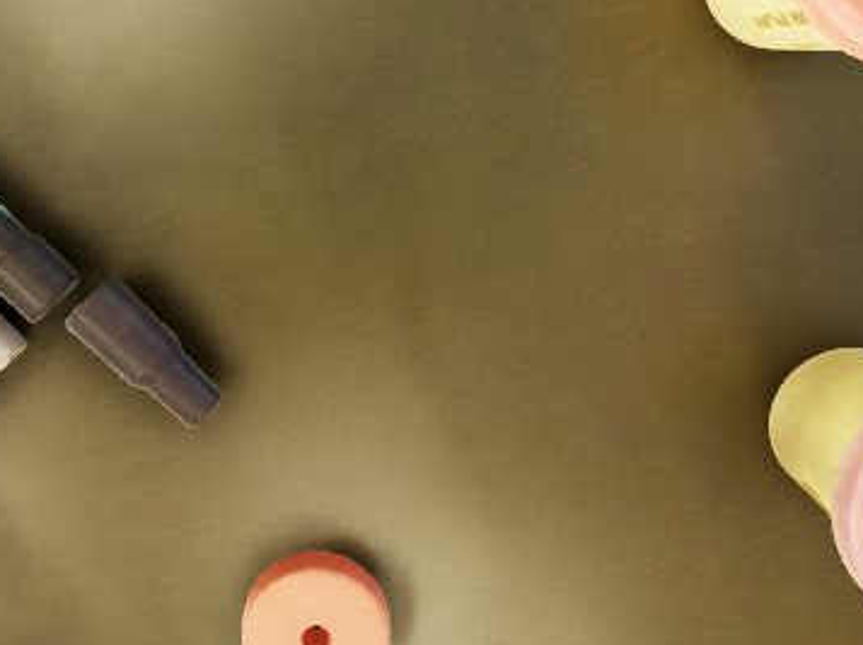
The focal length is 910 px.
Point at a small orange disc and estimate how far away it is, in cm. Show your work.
Pixel: (271, 617)
Edges: (242, 628), (388, 628)
Size in pixels = 388 − 242 = 146 px
Real size ≈ 3.6 cm
Depth = focal length × real size ÷ size in pixels = 910 × 3.6 ÷ 146 = 22.4 cm
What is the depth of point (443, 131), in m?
0.218
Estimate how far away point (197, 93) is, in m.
0.216
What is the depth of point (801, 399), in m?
0.215
